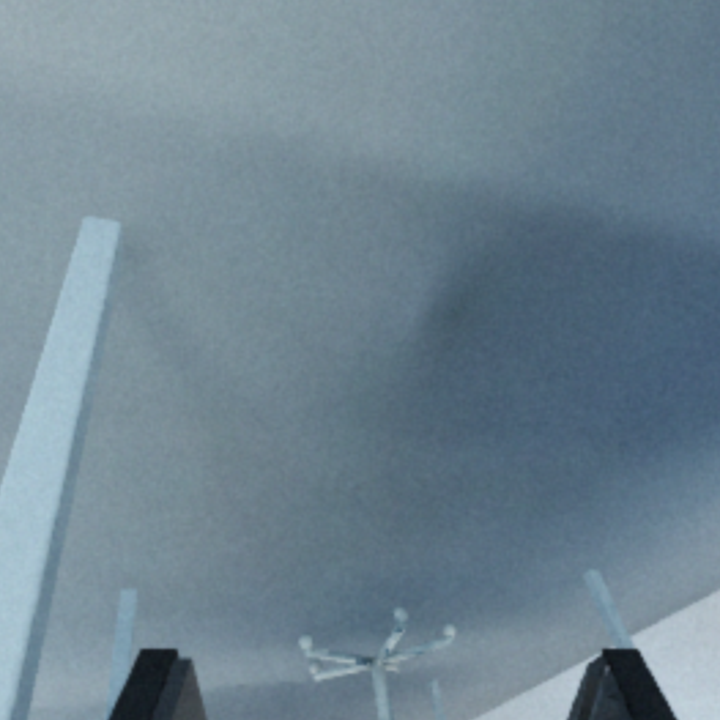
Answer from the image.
[INFO] fingertips to the spot at [6, 488] along approach axis: 24.9 centimeters
[INFO] the spot at [28, 557] depth along approach from the fingertips: 19.4 centimeters
[INFO] the spot at [28, 557] L/R of the fingertips: left
[INFO] lateral correction for the spot at [56, 537]: 22.1 centimeters left
